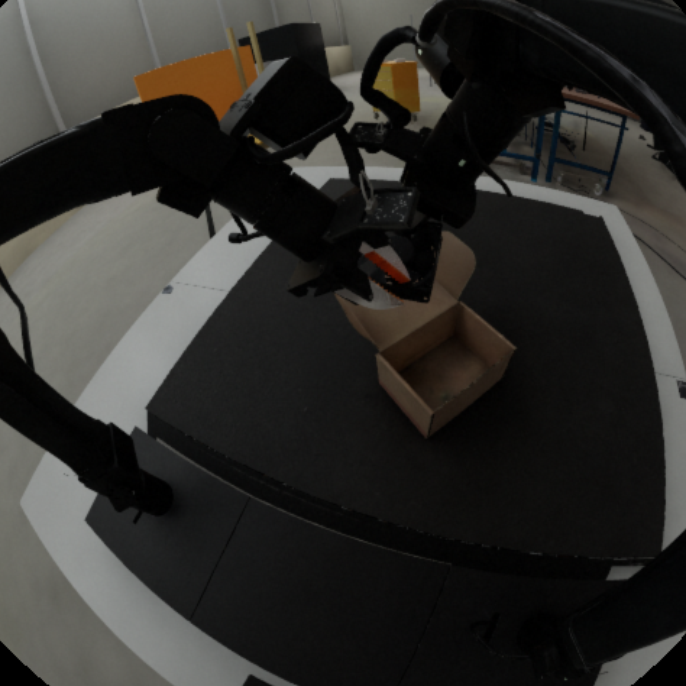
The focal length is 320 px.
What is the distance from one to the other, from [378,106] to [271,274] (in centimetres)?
58.6

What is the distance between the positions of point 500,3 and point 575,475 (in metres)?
0.538

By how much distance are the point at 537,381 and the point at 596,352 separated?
6.42 inches

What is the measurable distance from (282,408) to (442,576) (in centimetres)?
35.7

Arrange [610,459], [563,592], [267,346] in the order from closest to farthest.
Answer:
[563,592], [610,459], [267,346]

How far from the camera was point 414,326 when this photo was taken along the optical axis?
479mm

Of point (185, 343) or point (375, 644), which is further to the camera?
point (185, 343)

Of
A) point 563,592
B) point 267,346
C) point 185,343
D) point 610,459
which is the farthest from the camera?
point 185,343

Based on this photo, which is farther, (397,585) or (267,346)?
(267,346)

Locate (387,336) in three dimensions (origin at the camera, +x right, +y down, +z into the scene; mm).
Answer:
(66, -10, 473)

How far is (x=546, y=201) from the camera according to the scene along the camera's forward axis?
84.6cm

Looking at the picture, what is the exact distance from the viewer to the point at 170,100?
5.06 inches

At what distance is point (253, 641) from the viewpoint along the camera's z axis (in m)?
0.265

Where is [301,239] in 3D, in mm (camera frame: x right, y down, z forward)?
(-32, -79, 234)

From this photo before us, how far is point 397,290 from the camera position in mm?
320

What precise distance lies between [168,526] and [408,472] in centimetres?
36.5

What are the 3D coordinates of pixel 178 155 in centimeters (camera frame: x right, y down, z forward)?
(-9.9, -11.1, 15.0)

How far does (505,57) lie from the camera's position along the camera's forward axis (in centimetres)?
10.3

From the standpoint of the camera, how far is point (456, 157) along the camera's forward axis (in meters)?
0.209

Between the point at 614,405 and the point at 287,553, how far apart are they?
569 mm

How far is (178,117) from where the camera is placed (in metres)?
0.135

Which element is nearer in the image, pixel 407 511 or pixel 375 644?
pixel 375 644

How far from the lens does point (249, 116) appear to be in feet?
0.554
